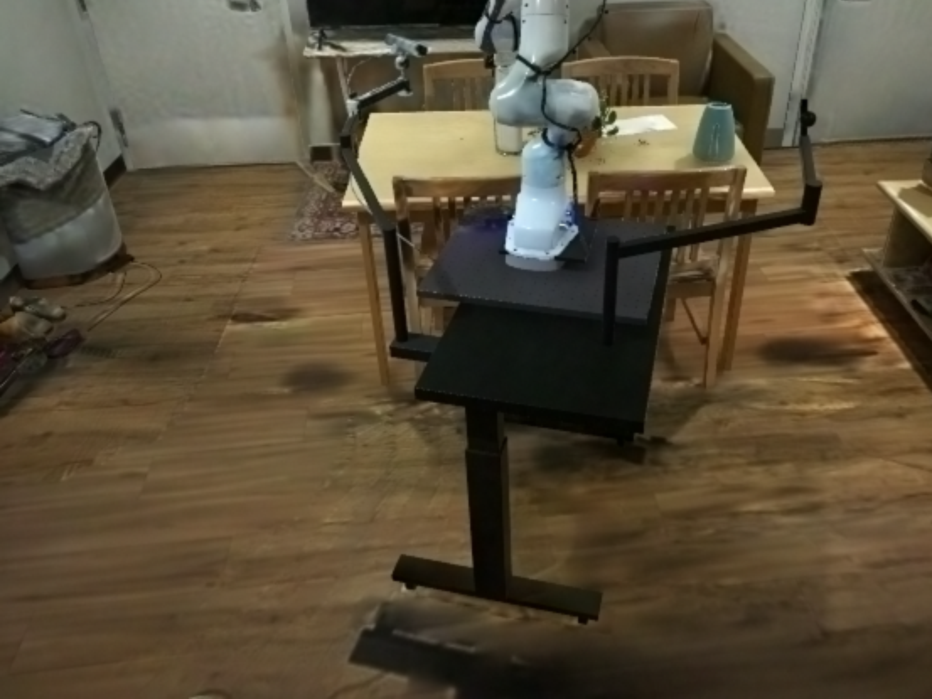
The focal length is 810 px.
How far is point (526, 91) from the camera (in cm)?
186.5
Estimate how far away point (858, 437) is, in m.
2.63
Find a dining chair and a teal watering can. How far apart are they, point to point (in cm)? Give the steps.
Dining chair: pixel (599, 69), depth ≈ 324.0 cm
Teal watering can: pixel (708, 149), depth ≈ 261.8 cm
Offset across the image ≈ 52.6 cm
Depth offset = 324.0 - 261.8 = 62.2 cm
Straight-line distance = √(offset across the image² + depth offset²) = √(52.6² + 62.2²) = 81.5 cm
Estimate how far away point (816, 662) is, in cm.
196.8
